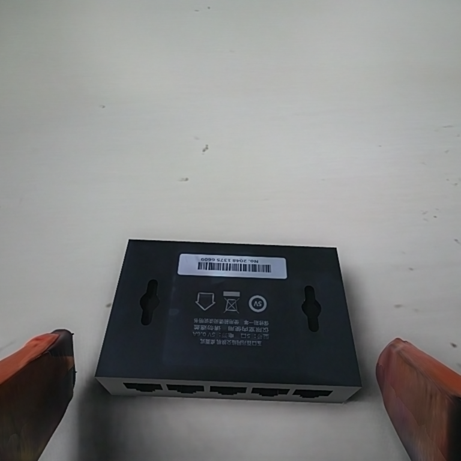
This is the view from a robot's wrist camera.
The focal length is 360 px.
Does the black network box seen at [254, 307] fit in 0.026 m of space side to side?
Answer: No.
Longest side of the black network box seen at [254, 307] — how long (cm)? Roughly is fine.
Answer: About 8 cm.
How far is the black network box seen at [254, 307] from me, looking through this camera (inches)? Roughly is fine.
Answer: About 5 in.
